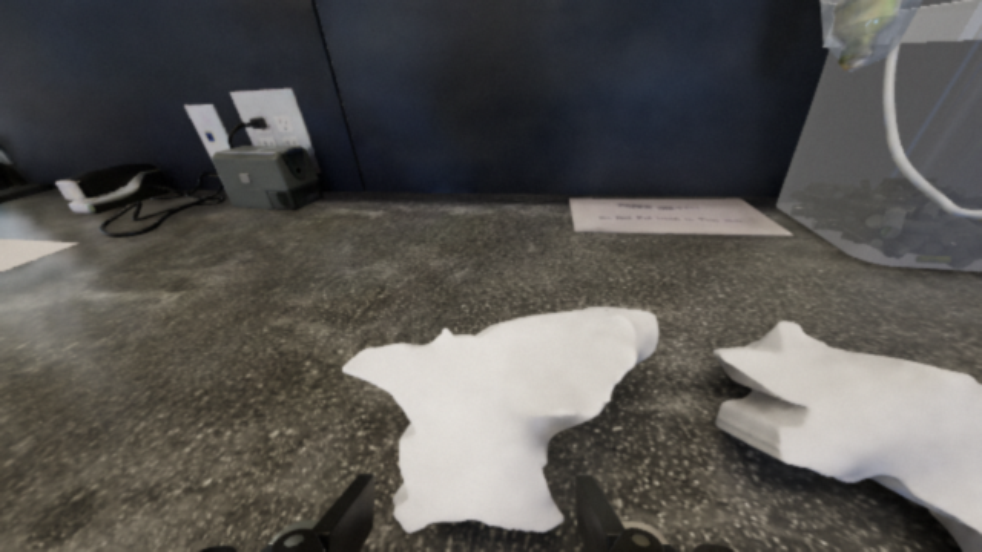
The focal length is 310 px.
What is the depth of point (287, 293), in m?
0.35
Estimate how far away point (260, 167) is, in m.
0.55
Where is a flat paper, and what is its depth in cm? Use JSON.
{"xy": [700, 220], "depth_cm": 45.1}
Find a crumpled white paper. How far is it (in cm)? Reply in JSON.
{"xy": [461, 413], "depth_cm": 14.4}
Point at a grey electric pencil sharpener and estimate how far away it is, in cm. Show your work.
Pixel: (280, 190)
Edges: (267, 146), (267, 210)
Size in pixels = 210 - 146 = 64 px
Physical size: about 11.4 cm
Depth = focal length * physical size / size in pixels = 310 * 11.4 / 64 = 55.2 cm
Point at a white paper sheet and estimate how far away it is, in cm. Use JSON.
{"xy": [9, 256], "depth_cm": 46.9}
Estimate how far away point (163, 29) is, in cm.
55.4
